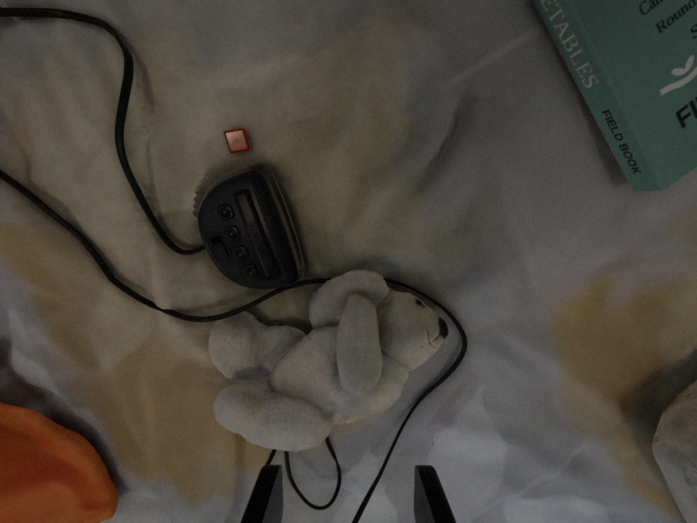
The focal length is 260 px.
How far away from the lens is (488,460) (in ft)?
1.01

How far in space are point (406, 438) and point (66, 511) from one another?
0.33m

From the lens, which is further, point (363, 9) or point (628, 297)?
point (628, 297)

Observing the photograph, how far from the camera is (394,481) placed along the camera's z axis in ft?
1.01

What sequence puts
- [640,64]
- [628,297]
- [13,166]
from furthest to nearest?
[628,297] > [13,166] > [640,64]

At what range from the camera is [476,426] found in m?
0.29

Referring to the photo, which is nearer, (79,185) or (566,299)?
(79,185)

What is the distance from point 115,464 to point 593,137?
1.724 feet

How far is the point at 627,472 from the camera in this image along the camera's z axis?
330 millimetres

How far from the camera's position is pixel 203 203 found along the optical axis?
18.4 centimetres

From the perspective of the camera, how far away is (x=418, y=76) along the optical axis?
7.45 inches

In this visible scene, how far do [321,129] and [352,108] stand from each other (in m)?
0.03

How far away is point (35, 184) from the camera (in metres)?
0.20

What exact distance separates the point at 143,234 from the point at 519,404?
1.340ft

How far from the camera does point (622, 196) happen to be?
0.23 meters

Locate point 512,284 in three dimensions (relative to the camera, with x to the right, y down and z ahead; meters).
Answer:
(0.156, 0.022, 0.247)

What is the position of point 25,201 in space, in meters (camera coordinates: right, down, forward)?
(-0.253, -0.047, 0.203)
